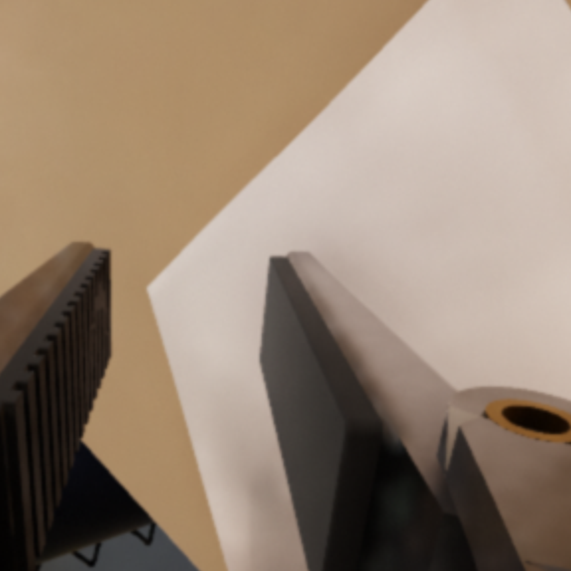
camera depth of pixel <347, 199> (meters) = 0.108
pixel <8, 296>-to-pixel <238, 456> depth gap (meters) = 0.063
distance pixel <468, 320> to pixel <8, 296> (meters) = 0.063
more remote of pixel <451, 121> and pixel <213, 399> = pixel <213, 399>
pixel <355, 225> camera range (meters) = 0.107
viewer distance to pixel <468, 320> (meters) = 0.094
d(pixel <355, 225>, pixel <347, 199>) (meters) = 0.004
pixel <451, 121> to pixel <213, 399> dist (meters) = 0.078
